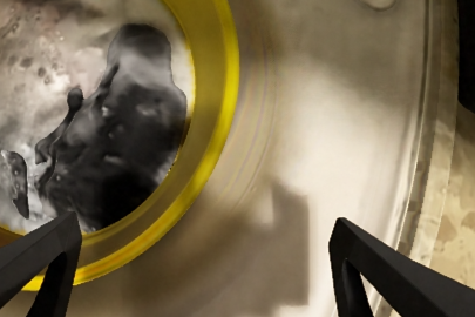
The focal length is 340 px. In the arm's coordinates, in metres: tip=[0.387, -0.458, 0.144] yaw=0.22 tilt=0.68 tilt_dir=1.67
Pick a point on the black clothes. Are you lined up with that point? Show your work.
Black clothes: at (140, 128)
Where the gripper would land if lowered vertically: (186, 209)
Error right in the picture ≈ -0.043 m
Error up in the picture ≈ 0.066 m
Picture right, in the arm's axes = (cos(yaw), sin(yaw)) = (cos(0.22), sin(0.22)) = (0.976, 0.218)
Picture up, in the arm's axes = (-sin(yaw), cos(yaw)) = (-0.218, 0.976)
Move = error right × picture right + error up × picture up = -0.043 × (0.976, 0.218) + 0.066 × (-0.218, 0.976) = (-0.056, 0.055) m
Goal = tip + move = (0.387, -0.458) + (-0.056, 0.055) = (0.331, -0.403) m
Length of the move = √((-0.056)² + 0.055²) = 0.078 m
Lined up (within 0.02 m)? 0.078 ≥ 0.02, so no
